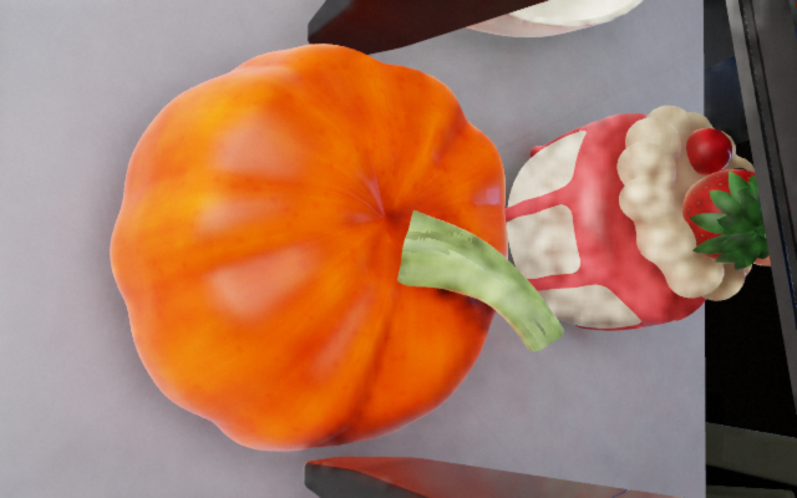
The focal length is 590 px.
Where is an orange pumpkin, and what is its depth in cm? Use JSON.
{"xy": [338, 235], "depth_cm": 9.1}
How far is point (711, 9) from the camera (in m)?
0.504
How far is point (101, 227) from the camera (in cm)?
12.6
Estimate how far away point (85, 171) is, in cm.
12.7
